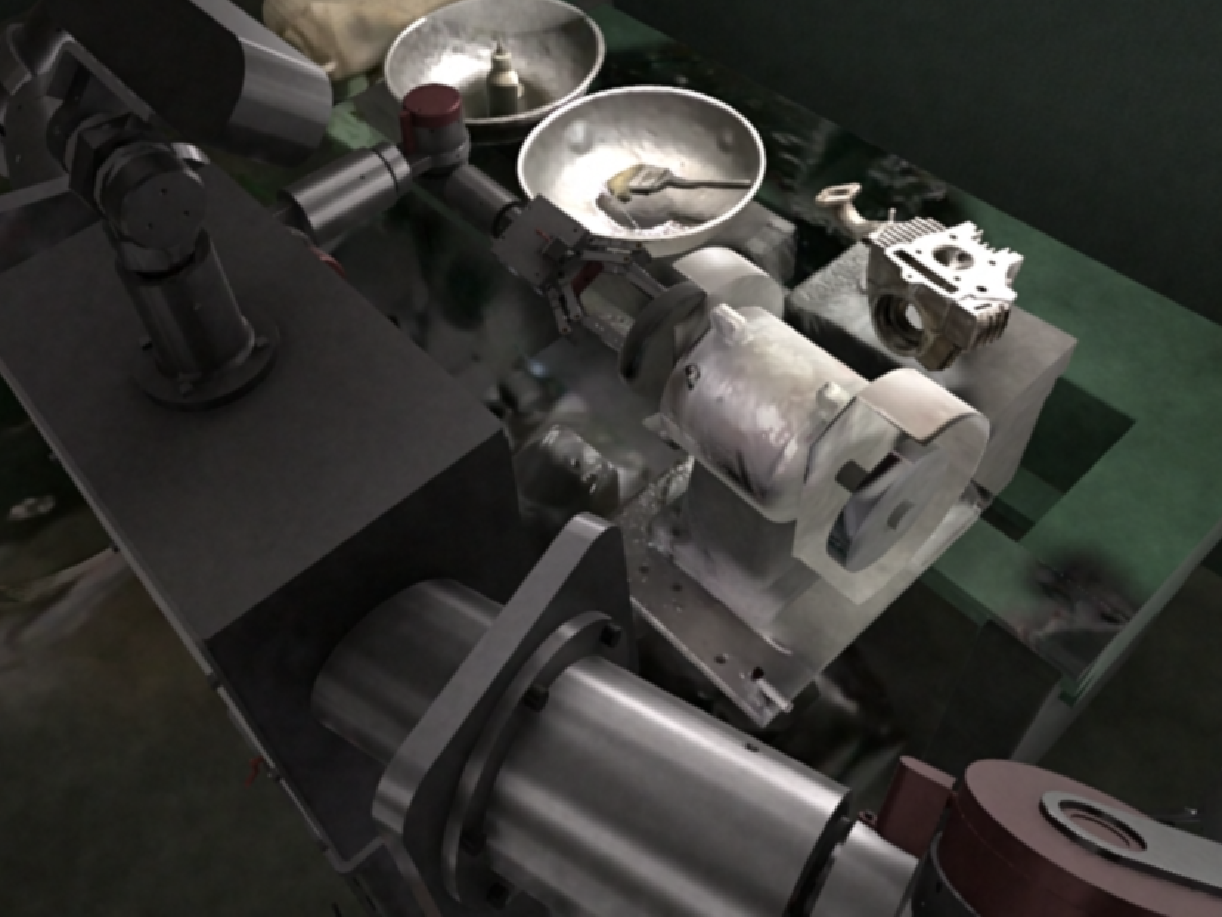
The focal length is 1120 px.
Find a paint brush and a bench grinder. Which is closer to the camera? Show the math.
Paint brush: pixel (657, 182), depth ~ 148.0 cm
Bench grinder: pixel (751, 508), depth ~ 102.1 cm
Depths: 102.1 < 148.0
Answer: bench grinder
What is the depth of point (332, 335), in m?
0.553
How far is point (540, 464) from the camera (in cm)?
214.1
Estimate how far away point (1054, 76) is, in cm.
180.0
